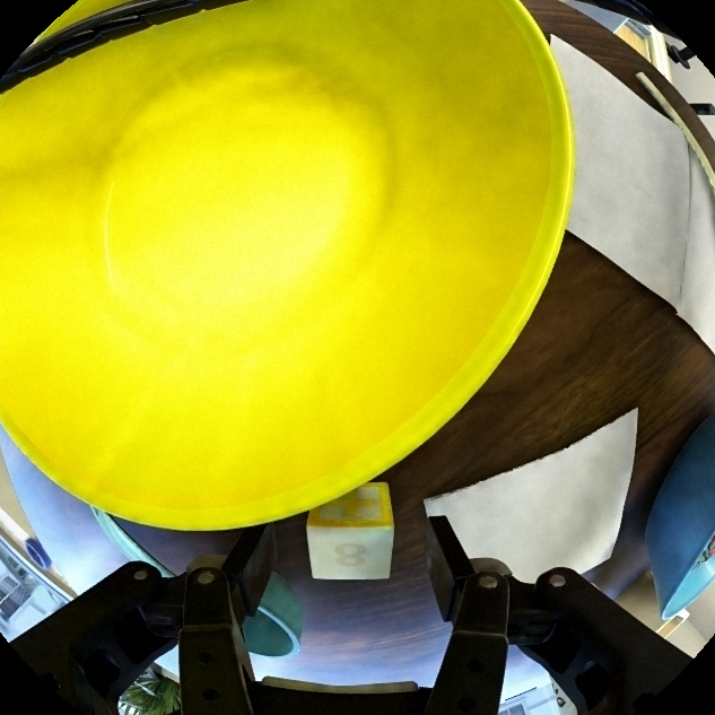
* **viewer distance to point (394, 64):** 64 mm
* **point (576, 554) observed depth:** 131 mm
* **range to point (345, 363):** 66 mm
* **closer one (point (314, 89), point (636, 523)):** point (314, 89)
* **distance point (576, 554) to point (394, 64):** 252 mm
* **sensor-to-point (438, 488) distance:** 122 mm
